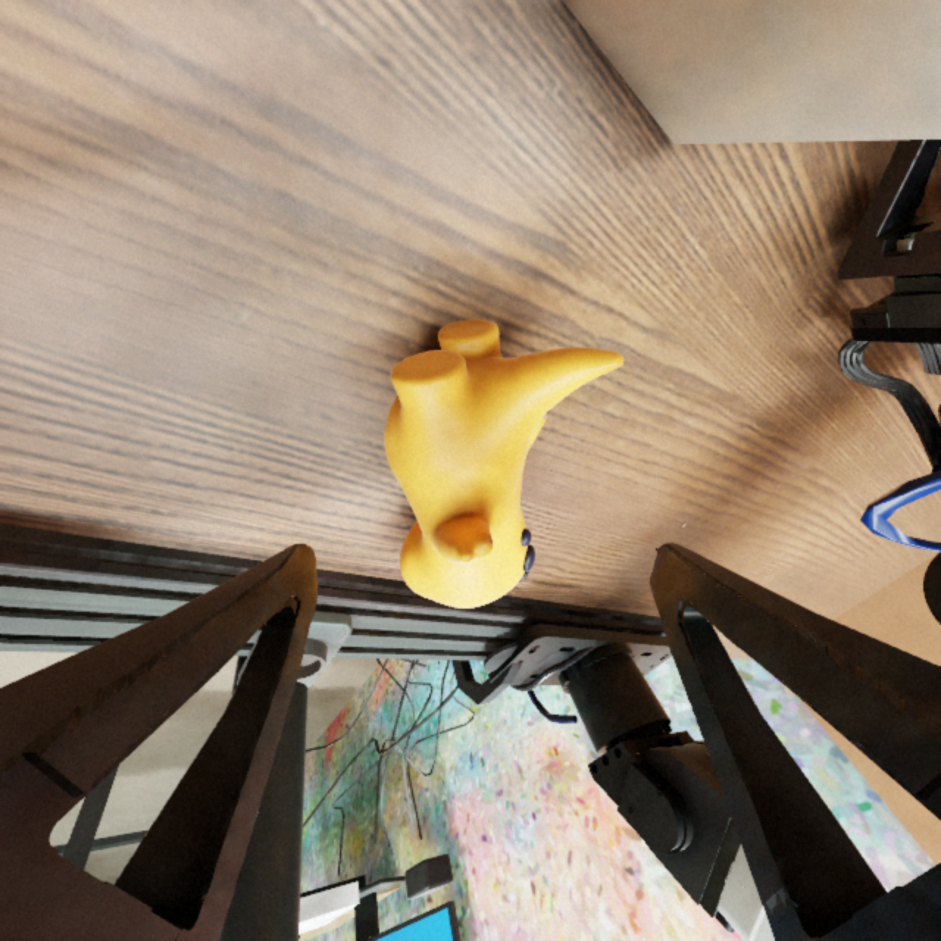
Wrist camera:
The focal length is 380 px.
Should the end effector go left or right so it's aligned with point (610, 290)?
Should be right.
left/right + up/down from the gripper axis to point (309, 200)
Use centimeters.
Aligning the claw with point (309, 200) in the end effector's frame takes 5.5 cm left and 8.3 cm up.
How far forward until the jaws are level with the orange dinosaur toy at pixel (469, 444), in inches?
I'd say 1.4 in.
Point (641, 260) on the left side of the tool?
No.
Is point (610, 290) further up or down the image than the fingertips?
In the image, point (610, 290) appears further up.
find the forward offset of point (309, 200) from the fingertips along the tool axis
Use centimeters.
Point (309, 200): 7.3 cm.
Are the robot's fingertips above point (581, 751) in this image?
Yes.
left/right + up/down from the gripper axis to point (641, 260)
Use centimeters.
It's 6.8 cm right and 6.6 cm up in the gripper's frame.
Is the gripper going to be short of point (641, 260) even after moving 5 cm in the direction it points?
Yes.
